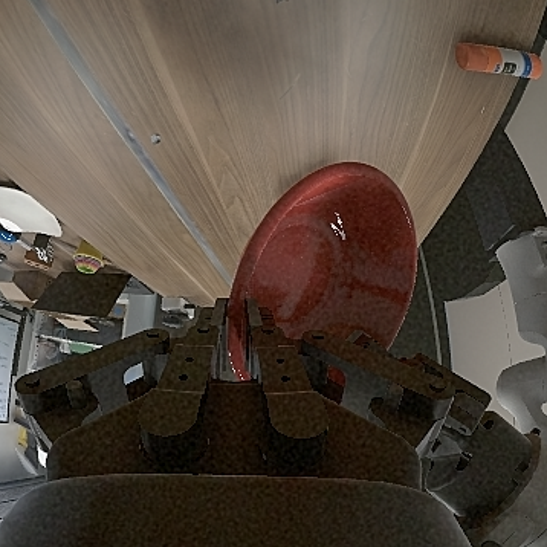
the spot at pixel (x=407, y=387) observed depth (inches)	3.0
the glue stick at pixel (x=500, y=63) depth value (inches)	7.1
the spot at pixel (x=118, y=385) camera depth (inches)	3.3
camera-to-spot at pixel (x=176, y=303) distance (inches)	37.7
